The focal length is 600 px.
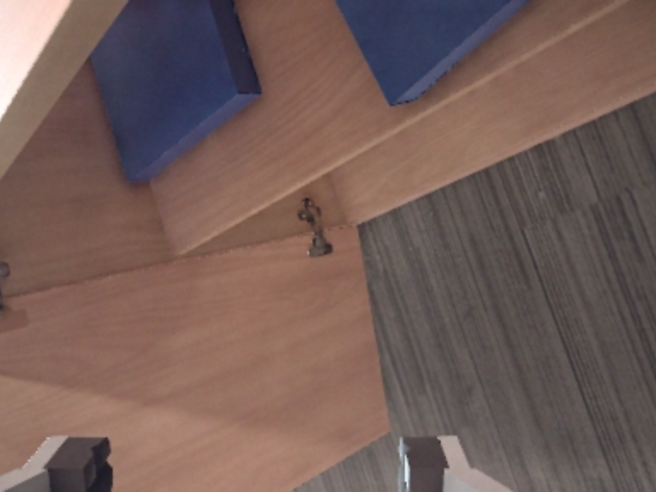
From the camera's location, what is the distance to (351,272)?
1233 millimetres

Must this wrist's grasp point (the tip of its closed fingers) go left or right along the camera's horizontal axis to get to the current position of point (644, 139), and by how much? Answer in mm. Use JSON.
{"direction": "right", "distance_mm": 487}

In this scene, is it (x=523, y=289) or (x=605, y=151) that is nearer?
(x=605, y=151)

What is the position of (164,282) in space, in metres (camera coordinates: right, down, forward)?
(-0.254, 0.057, 0.939)

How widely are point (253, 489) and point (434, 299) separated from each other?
1.623ft

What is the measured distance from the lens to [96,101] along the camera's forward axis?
37.41 inches

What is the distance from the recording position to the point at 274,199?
76.9 centimetres

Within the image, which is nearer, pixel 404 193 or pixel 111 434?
pixel 111 434

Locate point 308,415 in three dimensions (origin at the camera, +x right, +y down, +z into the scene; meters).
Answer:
(-0.037, 0.317, 1.127)

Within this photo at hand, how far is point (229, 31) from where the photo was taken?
2.414 ft

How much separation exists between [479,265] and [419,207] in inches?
6.61

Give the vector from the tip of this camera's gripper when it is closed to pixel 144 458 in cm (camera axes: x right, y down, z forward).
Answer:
(-25.4, 26.0, 73.5)

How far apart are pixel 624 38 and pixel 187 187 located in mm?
648

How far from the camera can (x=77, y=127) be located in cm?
91.7

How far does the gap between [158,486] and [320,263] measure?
486mm

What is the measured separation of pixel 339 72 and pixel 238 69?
5.67 inches

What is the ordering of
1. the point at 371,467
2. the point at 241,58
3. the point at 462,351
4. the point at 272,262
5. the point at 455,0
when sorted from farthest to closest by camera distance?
the point at 371,467 → the point at 462,351 → the point at 272,262 → the point at 241,58 → the point at 455,0

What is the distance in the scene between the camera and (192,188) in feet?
2.921

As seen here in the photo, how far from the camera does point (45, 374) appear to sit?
2.647 feet

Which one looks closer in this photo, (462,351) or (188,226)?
(188,226)

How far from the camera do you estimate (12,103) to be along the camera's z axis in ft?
0.794

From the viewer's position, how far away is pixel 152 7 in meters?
0.812

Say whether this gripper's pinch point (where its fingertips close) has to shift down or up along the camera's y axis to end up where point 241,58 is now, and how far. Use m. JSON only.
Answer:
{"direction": "up", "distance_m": 0.285}

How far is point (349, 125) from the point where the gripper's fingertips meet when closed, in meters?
0.530

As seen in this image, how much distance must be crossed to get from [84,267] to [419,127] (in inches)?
23.94

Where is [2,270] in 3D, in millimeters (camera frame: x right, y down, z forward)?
(-424, 32, 784)

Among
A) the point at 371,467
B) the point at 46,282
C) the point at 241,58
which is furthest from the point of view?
the point at 371,467
